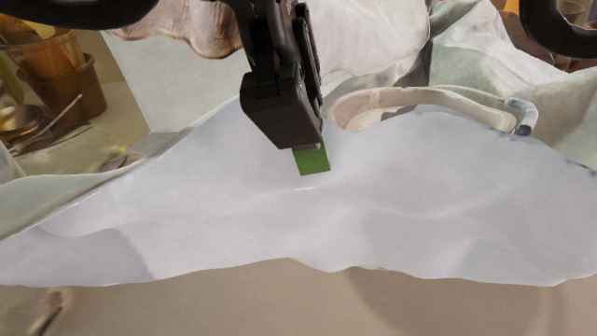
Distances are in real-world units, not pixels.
From the spot at x=287, y=174, how far is the spot at x=277, y=57? 12.5 cm
Which has the lower depth value, the spot at x=298, y=237 or the spot at x=549, y=104? the spot at x=298, y=237
Depth to the spot at x=2, y=178, please. 63.3 cm
Which sits closer to the camera, the spot at x=117, y=41 or the spot at x=287, y=174, in this frame? the spot at x=287, y=174
Compute the norm of the vector from the spot at x=298, y=237 to the spot at x=549, y=104. 56.0 cm
Does the spot at x=300, y=164 fall at a range of less than 50 cm from the camera? Yes or no? yes
